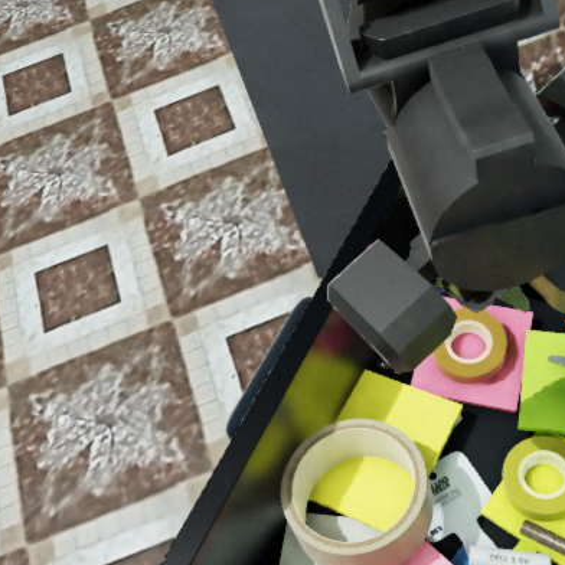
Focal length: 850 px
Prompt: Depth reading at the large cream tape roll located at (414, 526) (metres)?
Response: 0.496

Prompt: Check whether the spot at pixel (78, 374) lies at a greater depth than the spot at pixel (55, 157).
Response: nope

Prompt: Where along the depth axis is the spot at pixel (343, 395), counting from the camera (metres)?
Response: 0.596

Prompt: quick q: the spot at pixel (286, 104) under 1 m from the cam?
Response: yep

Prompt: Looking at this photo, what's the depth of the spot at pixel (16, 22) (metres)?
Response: 1.350

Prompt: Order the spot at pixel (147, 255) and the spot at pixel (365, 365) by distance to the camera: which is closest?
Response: spot at pixel (365, 365)

